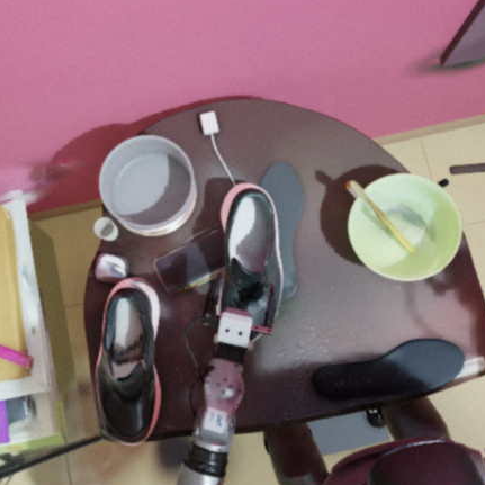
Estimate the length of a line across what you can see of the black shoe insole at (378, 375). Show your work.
Actual size ≈ 26.5 cm
Opposite edges: (315, 391), (464, 354)
Size in pixels = √((464 - 315)² + (391 - 354)²) = 154 px
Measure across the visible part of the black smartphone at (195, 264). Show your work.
Actual size ≈ 7.7 cm
Opposite edges: (186, 245), (204, 282)
Size in pixels = √((204 - 186)² + (282 - 245)²) = 41 px
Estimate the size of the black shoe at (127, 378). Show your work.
Actual size ≈ 29.2 cm
Opposite edges: (126, 279), (129, 445)
Size in pixels = √((129 - 126)² + (445 - 279)²) = 166 px
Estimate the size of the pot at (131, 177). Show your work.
Actual size ≈ 19.2 cm
Opposite edges: (113, 149), (185, 220)
Size in pixels = √((185 - 113)² + (220 - 149)²) = 101 px
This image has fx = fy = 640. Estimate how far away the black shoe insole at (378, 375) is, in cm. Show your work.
Distance = focal length × actual size / size in pixels = 640 × 26.5 / 154 = 110.1 cm
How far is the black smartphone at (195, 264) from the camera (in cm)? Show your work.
Distance = focal length × actual size / size in pixels = 640 × 7.7 / 41 = 120.2 cm
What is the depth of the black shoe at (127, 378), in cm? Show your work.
Distance = focal length × actual size / size in pixels = 640 × 29.2 / 166 = 112.6 cm
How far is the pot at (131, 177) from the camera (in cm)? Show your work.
Distance = focal length × actual size / size in pixels = 640 × 19.2 / 101 = 121.7 cm
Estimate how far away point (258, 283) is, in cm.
109.5
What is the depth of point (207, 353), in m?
1.018
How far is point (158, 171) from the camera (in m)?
1.265
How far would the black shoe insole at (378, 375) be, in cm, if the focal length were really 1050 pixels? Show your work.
Distance = focal length × actual size / size in pixels = 1050 × 26.5 / 154 = 180.7 cm
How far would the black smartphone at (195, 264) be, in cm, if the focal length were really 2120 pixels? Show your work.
Distance = focal length × actual size / size in pixels = 2120 × 7.7 / 41 = 398.1 cm
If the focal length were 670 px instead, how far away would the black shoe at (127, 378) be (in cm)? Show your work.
Distance = focal length × actual size / size in pixels = 670 × 29.2 / 166 = 117.9 cm
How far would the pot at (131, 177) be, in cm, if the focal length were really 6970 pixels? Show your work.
Distance = focal length × actual size / size in pixels = 6970 × 19.2 / 101 = 1325.0 cm
